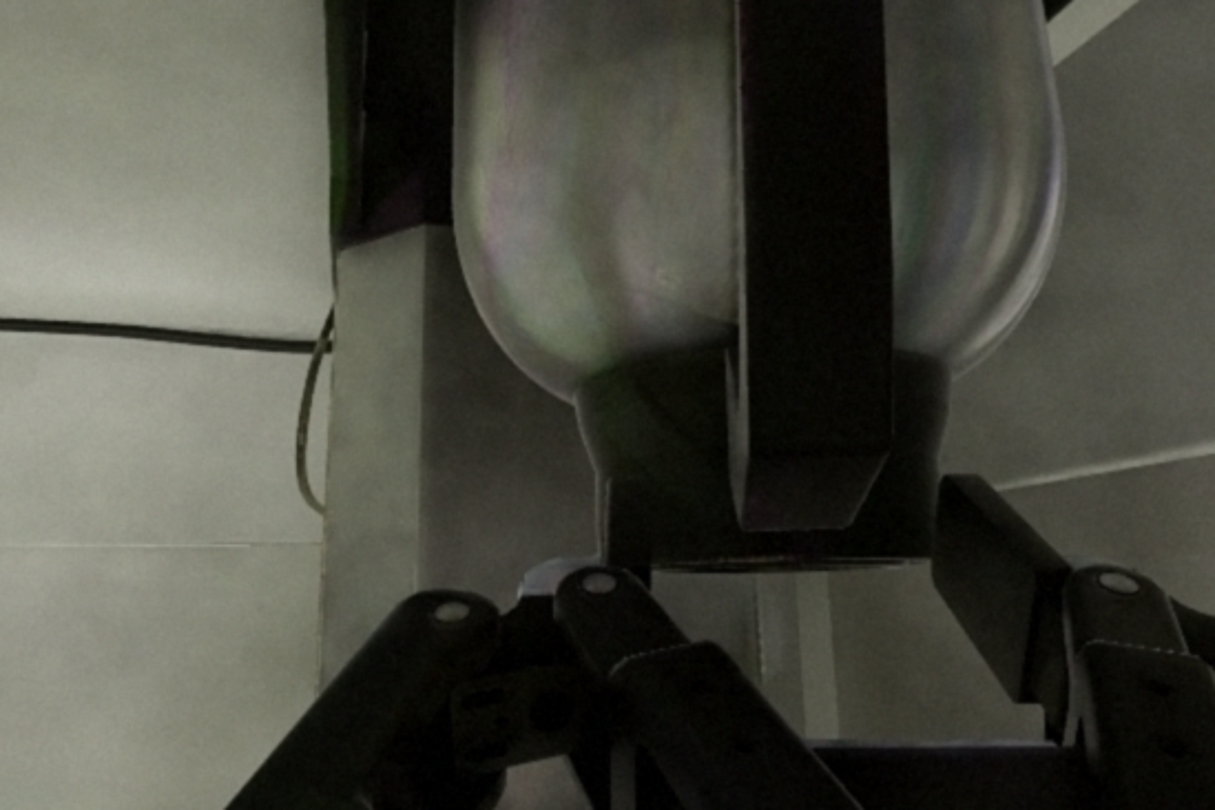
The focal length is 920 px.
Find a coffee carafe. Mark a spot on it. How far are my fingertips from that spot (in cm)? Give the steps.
Where the fingertips would meet: at (786, 515), depth ≈ 16.9 cm
Coffee carafe: at (784, 27), depth ≈ 14.1 cm
Ahead = object depth - fingertip depth = 14.1 - 16.9 = -2.8 cm
Right of the fingertips ≈ -0.6 cm
Down from the fingertips ≈ -7.9 cm
Distance = √(ahead² + right² + down²) = √((-2.8)² + (-0.6)² + (-7.9)²) = 8.4 cm
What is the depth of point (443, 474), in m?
0.341
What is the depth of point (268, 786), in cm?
8.5
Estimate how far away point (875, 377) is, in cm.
13.6
